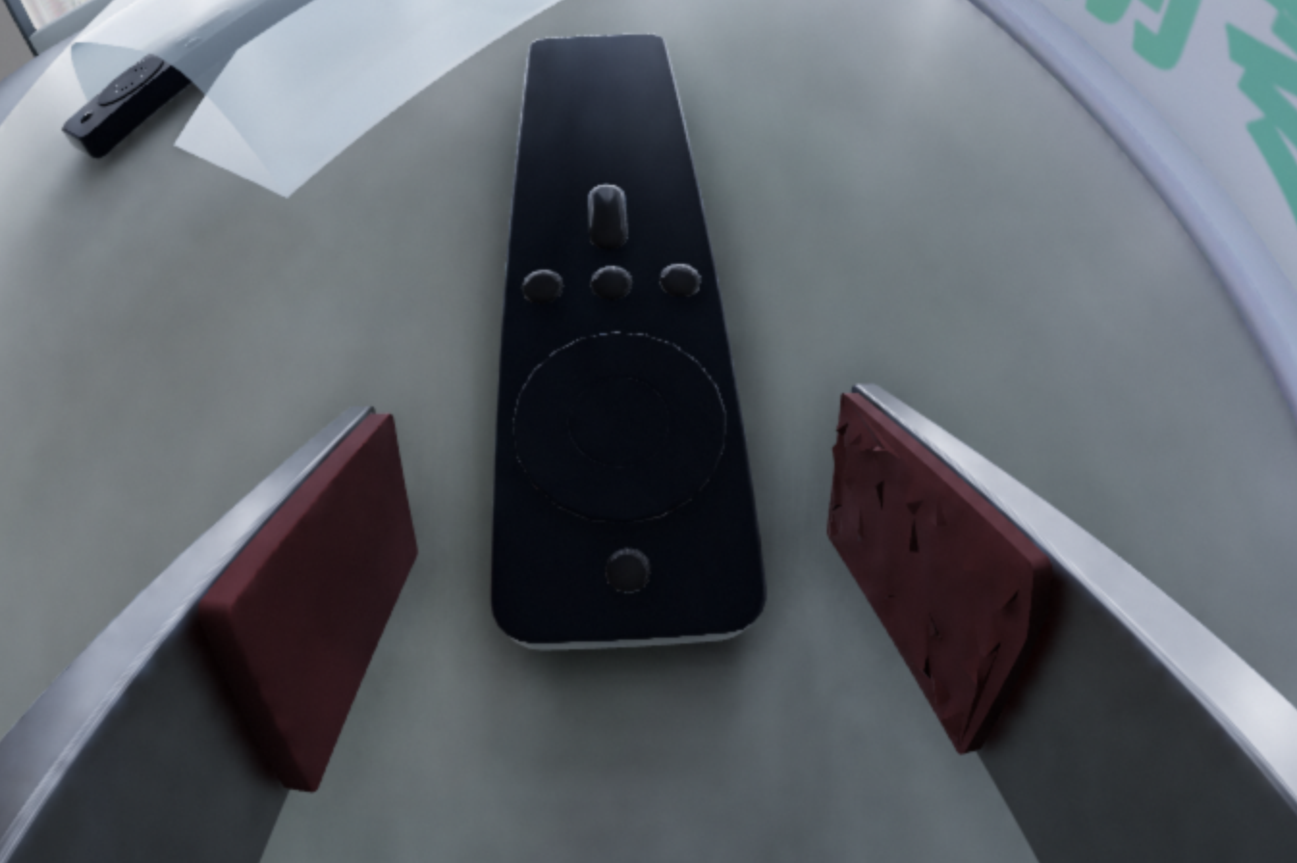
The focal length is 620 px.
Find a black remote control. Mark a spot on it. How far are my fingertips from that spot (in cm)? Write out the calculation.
Where the fingertips would meet: at (618, 478), depth ≈ 8.0 cm
Black remote control: at (586, 557), depth ≈ 8.0 cm
Forward = object depth − fingertip depth = 8.0 − 8.0 = 0.0 cm
Right of the fingertips ≈ -0.4 cm
Down from the fingertips ≈ 1.1 cm
Distance = √(forward² + right² + down²) = √(0.0² + (-0.4)² + 1.1²) = 1.2 cm
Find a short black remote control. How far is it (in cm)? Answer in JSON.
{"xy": [116, 103], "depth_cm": 15.1}
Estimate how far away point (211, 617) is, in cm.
3.6
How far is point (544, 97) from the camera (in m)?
0.130
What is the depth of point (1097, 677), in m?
0.031
